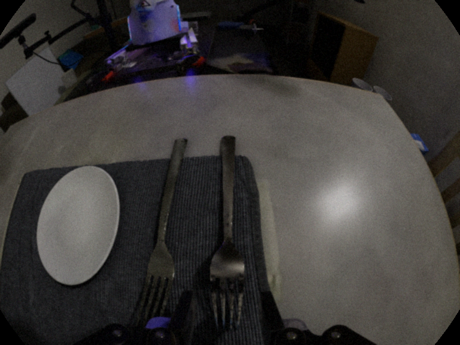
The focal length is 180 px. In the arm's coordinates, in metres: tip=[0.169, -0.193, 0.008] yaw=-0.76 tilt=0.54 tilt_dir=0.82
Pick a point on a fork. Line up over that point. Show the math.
Fork: pixel (234, 269)
Spot straight below the gripper: (228, 296)
Offset right in the picture ≈ 0.005 m
Offset up in the picture ≈ 0.023 m
Picture right, in the arm's axes = (cos(yaw), sin(yaw)) = (cos(-0.76), sin(-0.76)) = (0.725, -0.689)
Picture up, in the arm's axes = (-sin(yaw), cos(yaw)) = (0.689, 0.725)
Move = offset right · picture right + offset up · picture up = 0.005 · (0.725, -0.689) + 0.023 · (0.689, 0.725) = (0.019, 0.013) m
Goal = tip + move = (0.169, -0.193) + (0.019, 0.013) = (0.188, -0.180) m
Length of the move = √(0.019² + 0.013²) = 0.023 m
Already lined up (within 0.02 m)? 0.023 ≥ 0.02, so no
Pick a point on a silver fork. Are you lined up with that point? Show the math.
Silver fork: pixel (159, 259)
Spot straight below the gripper: (228, 296)
Offset right in the picture ≈ -0.059 m
Offset up in the picture ≈ 0.028 m
Picture right, in the arm's axes = (cos(yaw), sin(yaw)) = (cos(-0.76), sin(-0.76)) = (0.725, -0.689)
Picture up, in the arm's axes = (-sin(yaw), cos(yaw)) = (0.689, 0.725)
Move = offset right · picture right + offset up · picture up = -0.059 · (0.725, -0.689) + 0.028 · (0.689, 0.725) = (-0.023, 0.061) m
Goal = tip + move = (0.169, -0.193) + (-0.023, 0.061) = (0.146, -0.132) m
Length of the move = √((-0.023)² + 0.061²) = 0.065 m
Lined up (within 0.02 m)? 0.065 ≥ 0.02, so no
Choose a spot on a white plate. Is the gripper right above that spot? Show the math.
White plate: pixel (87, 239)
Spot straight below the gripper: (228, 296)
Offset right in the picture ≈ -0.144 m
Offset up in the picture ≈ 0.034 m
Picture right, in the arm's axes = (cos(yaw), sin(yaw)) = (cos(-0.76), sin(-0.76)) = (0.725, -0.689)
Picture up, in the arm's axes = (-sin(yaw), cos(yaw)) = (0.689, 0.725)
Move = offset right · picture right + offset up · picture up = -0.144 · (0.725, -0.689) + 0.034 · (0.689, 0.725) = (-0.081, 0.124) m
Goal = tip + move = (0.169, -0.193) + (-0.081, 0.124) = (0.088, -0.069) m
Length of the move = √((-0.081)² + 0.124²) = 0.148 m
Lined up (within 0.02 m)? 0.148 ≥ 0.02, so no
